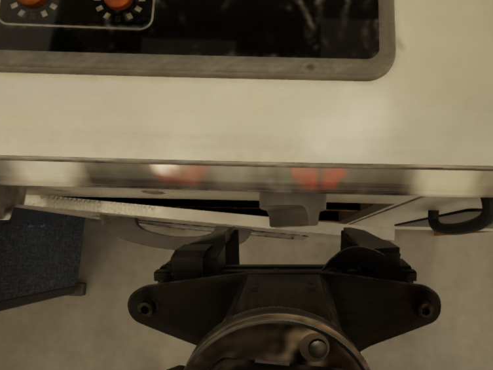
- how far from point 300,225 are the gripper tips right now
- around 17 mm
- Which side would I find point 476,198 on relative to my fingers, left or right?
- right
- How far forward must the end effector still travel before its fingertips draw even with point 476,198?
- around 49 mm
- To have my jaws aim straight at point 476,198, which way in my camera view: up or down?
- up
